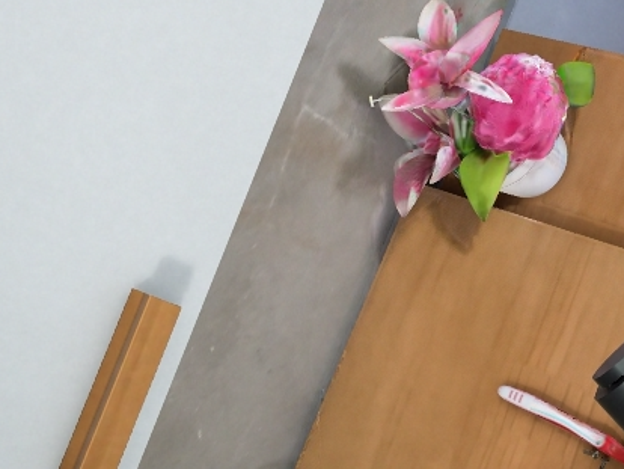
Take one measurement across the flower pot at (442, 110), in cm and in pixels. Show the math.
True span ~ 14.8 cm
Edges: (369, 99), (562, 129)
Apparent span = sqrt((562 - 369)**2 + (129 - 99)**2) = 195 px
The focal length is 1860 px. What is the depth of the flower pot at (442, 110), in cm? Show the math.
Depth = focal length * true span / apparent span = 1860 * 14.8 / 195 = 141.2 cm
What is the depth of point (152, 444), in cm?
137.3
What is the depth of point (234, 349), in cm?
142.2
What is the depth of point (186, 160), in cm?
87.1
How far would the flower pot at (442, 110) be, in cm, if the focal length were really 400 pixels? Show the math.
Depth = focal length * true span / apparent span = 400 * 14.8 / 195 = 30.4 cm
